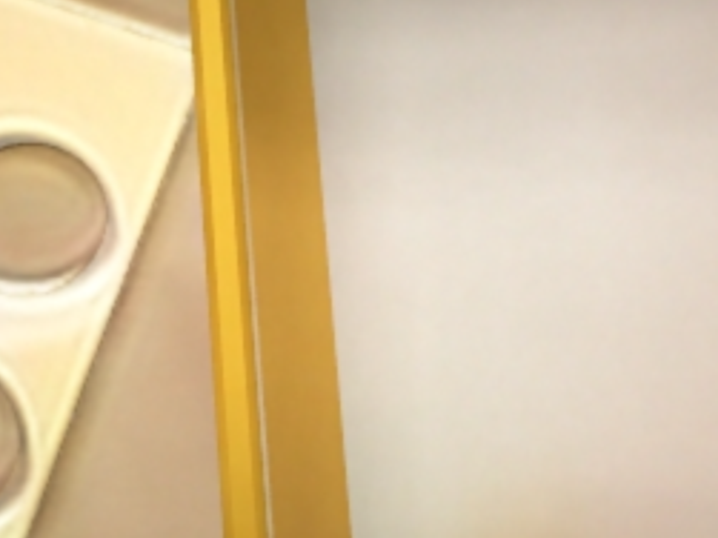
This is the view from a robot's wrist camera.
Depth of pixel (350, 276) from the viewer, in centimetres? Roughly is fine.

12 cm.

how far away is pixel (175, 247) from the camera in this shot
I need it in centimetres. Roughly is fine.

That's 25 cm.

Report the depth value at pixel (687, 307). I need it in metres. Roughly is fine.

0.12 m, roughly.

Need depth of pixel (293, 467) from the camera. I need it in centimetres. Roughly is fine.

About 12 cm from the camera.

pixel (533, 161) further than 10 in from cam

no

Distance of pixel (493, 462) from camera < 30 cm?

yes

